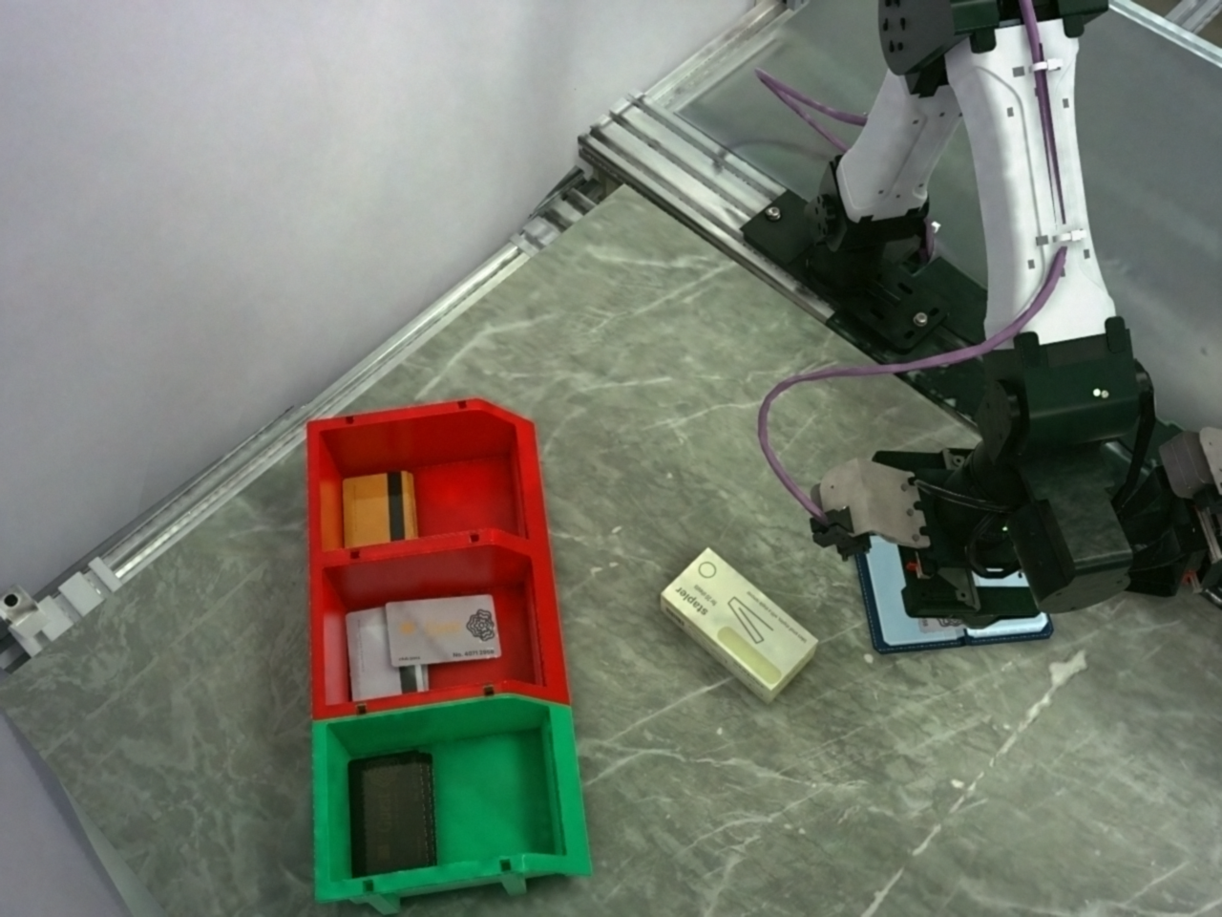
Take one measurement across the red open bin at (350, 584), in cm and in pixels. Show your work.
True size ≈ 18.6 cm
Edge pixels: (310, 636), (559, 621)
Apparent size = √((559 − 310)² + (636 − 621)²) = 249 px
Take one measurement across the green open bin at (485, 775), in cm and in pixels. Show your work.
True size ≈ 18.6 cm
Edge pixels: (314, 822), (580, 784)
Apparent size = √((580 − 314)² + (822 − 784)²) = 269 px
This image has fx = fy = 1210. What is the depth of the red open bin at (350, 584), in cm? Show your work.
Depth = focal length × true size / apparent size = 1210 × 18.6 / 249 = 90.4 cm
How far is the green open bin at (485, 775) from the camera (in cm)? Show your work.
Depth = focal length × true size / apparent size = 1210 × 18.6 / 269 = 83.7 cm
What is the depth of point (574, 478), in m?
1.03
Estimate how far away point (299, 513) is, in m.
1.02
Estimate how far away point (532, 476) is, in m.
0.99
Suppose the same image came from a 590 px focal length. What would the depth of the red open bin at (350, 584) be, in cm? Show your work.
Depth = focal length × true size / apparent size = 590 × 18.6 / 249 = 44.1 cm
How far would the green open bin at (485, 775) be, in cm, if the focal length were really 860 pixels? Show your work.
Depth = focal length × true size / apparent size = 860 × 18.6 / 269 = 59.5 cm
